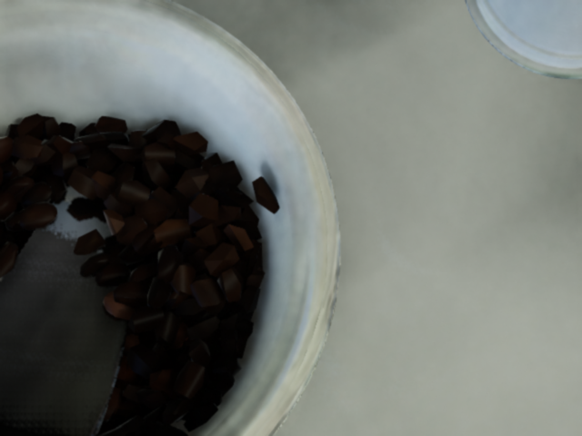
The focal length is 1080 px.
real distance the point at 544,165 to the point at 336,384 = 101 millimeters
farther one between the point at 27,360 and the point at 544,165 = the point at 544,165
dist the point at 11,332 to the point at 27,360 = 10 millimeters
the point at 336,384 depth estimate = 335 millimeters
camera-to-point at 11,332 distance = 305 millimeters
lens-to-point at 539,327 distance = 342 millimeters
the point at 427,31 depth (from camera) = 370 millimeters
